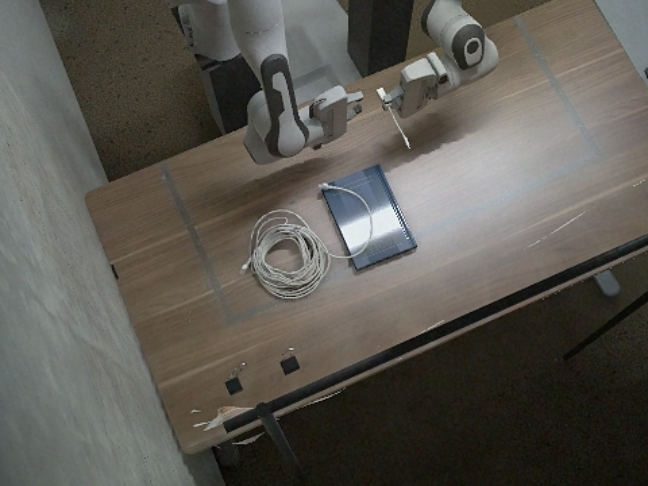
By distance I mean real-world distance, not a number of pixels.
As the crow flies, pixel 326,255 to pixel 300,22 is 111 centimetres.
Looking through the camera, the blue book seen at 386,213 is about 220 centimetres away.
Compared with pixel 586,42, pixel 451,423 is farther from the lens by 53 centimetres.
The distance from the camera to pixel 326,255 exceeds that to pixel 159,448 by 40 centimetres.
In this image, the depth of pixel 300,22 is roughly 298 centimetres.
